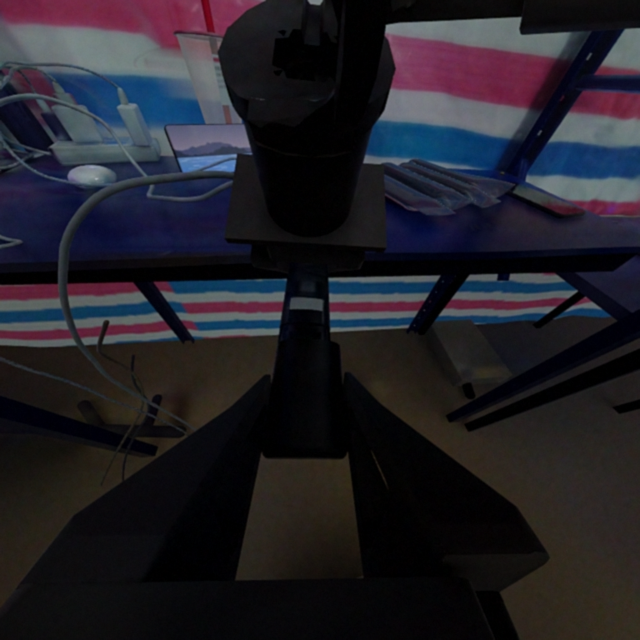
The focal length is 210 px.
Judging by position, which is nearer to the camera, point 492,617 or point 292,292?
point 492,617

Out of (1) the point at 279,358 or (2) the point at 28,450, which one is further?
(2) the point at 28,450

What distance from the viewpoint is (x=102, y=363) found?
931 mm

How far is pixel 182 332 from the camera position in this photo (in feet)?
3.212

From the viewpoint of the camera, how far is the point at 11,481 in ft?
2.177

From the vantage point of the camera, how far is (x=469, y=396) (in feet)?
2.977

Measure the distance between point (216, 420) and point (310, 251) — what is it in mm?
115

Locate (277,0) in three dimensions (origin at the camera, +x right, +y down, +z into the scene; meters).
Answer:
(-0.016, -0.121, 0.079)

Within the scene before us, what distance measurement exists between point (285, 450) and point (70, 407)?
123.2 cm

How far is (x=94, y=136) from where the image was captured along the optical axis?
0.402 m

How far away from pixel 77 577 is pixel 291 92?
0.404ft

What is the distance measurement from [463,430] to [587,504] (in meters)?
0.407

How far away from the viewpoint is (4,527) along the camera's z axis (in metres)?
0.600

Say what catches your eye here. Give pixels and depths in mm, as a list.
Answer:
- white power strip (109, 147): 406 mm
- smartphone (530, 196): 429 mm
- clear sleeve (401, 197): 352 mm
- white charger (126, 109): 377 mm

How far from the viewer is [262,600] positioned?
30 mm

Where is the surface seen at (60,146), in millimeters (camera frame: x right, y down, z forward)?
(-484, -324, 388)

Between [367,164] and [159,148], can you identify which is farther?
[159,148]

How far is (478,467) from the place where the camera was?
76.5cm
